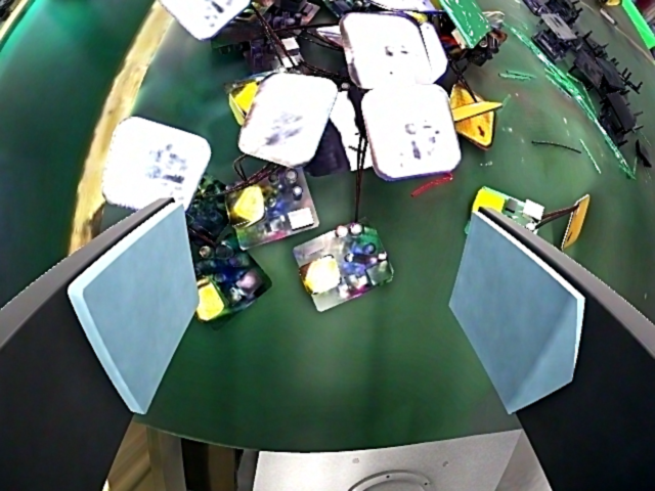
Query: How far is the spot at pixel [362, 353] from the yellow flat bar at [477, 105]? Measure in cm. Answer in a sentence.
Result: The actual distance between the spot at pixel [362, 353] and the yellow flat bar at [477, 105] is close to 16.3 cm.
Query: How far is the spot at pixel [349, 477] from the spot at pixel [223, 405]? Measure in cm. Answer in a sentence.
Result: The actual distance between the spot at pixel [349, 477] and the spot at pixel [223, 405] is close to 44.4 cm.
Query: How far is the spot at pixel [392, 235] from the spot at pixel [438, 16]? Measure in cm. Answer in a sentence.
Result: The actual distance between the spot at pixel [392, 235] and the spot at pixel [438, 16] is close to 15.3 cm.
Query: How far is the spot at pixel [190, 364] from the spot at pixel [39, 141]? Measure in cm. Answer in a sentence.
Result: The actual distance between the spot at pixel [190, 364] and the spot at pixel [39, 141] is close to 26.5 cm.
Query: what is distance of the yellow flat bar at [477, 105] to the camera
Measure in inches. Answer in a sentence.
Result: The z-distance from the camera to the yellow flat bar at [477, 105] is 5.7 in.
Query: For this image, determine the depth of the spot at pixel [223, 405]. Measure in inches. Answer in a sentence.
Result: The range from the camera to the spot at pixel [223, 405] is 6.4 in.
